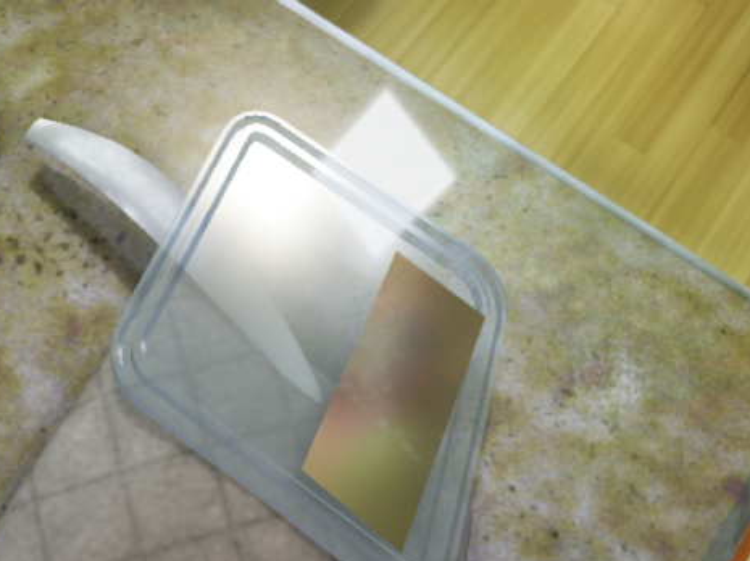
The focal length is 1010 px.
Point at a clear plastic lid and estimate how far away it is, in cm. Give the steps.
Location: (357, 363)
Opposite edges: (161, 240), (478, 455)
Apparent size = √((478 - 161)² + (455 - 240)²) = 383 px
Actual size ≈ 13.6 cm
Depth = focal length × actual size / apparent size = 1010 × 13.6 / 383 = 35.9 cm
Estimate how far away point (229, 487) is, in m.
0.336
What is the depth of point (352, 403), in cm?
34.4
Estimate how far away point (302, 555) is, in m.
0.331
